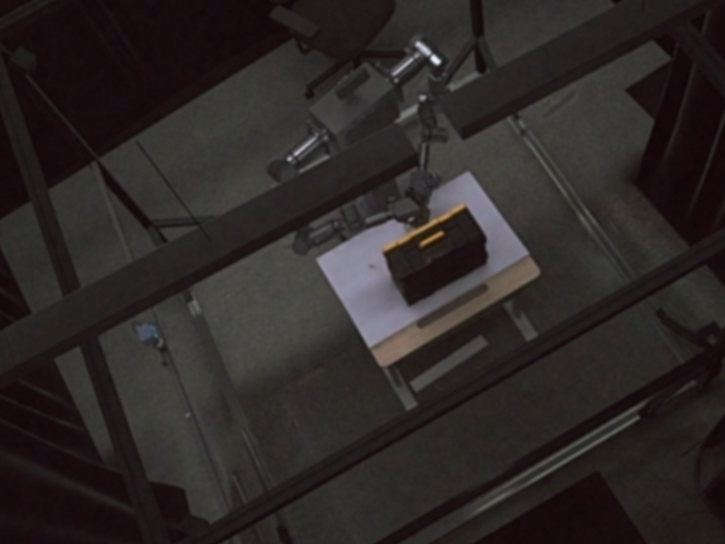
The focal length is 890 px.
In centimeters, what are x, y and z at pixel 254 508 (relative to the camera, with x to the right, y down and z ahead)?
(-28.4, 62.0, 233.1)

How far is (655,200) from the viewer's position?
4551mm

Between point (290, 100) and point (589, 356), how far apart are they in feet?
7.53

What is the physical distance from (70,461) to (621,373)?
8.336 feet

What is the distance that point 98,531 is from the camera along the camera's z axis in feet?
10.99

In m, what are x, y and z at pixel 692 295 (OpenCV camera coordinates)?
(1.630, 0.118, 4.370)

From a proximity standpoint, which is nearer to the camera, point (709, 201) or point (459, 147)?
point (709, 201)

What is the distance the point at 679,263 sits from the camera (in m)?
2.40

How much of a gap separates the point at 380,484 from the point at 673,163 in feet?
6.77

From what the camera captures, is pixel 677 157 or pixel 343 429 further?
pixel 343 429

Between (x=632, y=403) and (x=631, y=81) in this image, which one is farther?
(x=631, y=81)

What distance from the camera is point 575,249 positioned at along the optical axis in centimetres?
457.2

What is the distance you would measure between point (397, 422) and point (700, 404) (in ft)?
7.73

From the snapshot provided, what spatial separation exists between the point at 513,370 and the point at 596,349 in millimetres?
2127

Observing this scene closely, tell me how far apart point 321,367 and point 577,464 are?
134.6 centimetres

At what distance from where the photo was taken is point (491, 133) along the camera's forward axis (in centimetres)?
493.2

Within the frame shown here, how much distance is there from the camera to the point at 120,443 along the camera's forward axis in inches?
97.11

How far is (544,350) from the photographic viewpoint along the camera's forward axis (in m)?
2.36

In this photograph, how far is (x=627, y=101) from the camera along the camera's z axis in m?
4.87

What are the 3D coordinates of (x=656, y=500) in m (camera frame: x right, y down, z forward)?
(1.334, 1.036, 4.021)

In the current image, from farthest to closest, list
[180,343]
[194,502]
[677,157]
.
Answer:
[180,343]
[194,502]
[677,157]

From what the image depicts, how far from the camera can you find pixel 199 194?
5.10 m

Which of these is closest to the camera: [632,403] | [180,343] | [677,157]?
[632,403]
